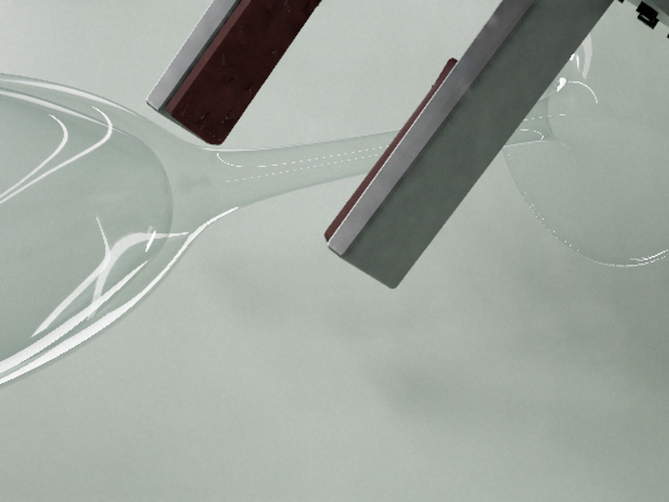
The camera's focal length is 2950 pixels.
[INFO] point (x=215, y=103) z distance from camera (centimeters): 56.5
[INFO] Euclidean point (x=358, y=240)–point (x=662, y=11) (centimeters): 6.7
[INFO] point (x=495, y=107) to point (x=195, y=73) straight line (centimeters): 6.4
[INFO] point (x=358, y=240) z-depth (centimeters): 52.4
[INFO] point (x=495, y=107) z-depth (centimeters): 52.7
[INFO] depth reading for point (x=390, y=220) (centimeters): 52.6
[INFO] Euclidean point (x=390, y=220)–point (x=215, y=103) (centimeters): 5.6
[INFO] camera range to point (x=195, y=73) (centimeters): 55.9
